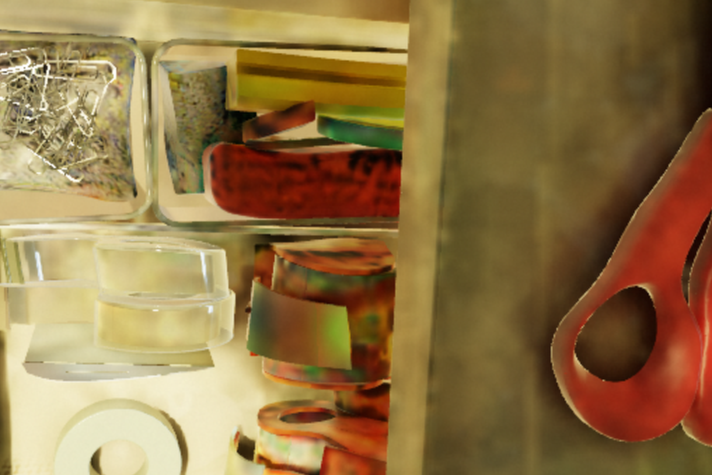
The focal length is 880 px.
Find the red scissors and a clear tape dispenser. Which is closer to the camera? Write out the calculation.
Red scissors: pixel (686, 374), depth ~ 25.5 cm
Clear tape dispenser: pixel (31, 258), depth ~ 37.4 cm
Compare the depths: 25.5 < 37.4
Closer to the camera: red scissors
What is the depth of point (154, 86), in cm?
34.2
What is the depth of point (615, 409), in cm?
25.4
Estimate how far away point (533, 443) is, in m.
0.259
